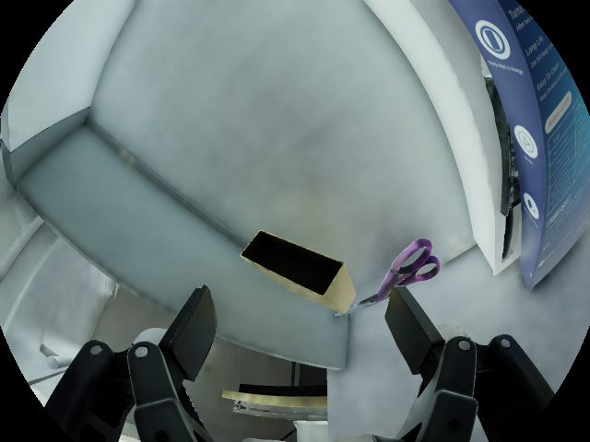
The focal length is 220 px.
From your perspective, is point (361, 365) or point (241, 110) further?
point (361, 365)

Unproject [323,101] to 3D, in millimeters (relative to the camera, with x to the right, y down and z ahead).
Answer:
(15, -62, 100)

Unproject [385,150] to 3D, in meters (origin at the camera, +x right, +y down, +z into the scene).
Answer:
(0.054, -0.042, 0.115)

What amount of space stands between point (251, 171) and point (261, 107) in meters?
0.041

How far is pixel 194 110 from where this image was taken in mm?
103

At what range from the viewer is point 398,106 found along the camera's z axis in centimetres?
9.7

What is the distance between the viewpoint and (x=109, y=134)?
0.106m

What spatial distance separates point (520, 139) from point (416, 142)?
0.065 metres

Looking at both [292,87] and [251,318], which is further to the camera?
[251,318]

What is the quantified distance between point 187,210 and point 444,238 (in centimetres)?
21.4

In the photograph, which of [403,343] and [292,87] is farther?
[292,87]

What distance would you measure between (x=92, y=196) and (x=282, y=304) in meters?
0.166

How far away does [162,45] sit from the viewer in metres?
0.075

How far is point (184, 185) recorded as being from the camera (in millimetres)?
136

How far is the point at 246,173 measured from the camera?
130 millimetres

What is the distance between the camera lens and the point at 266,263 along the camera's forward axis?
0.390 feet

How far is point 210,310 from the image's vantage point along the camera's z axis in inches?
3.33
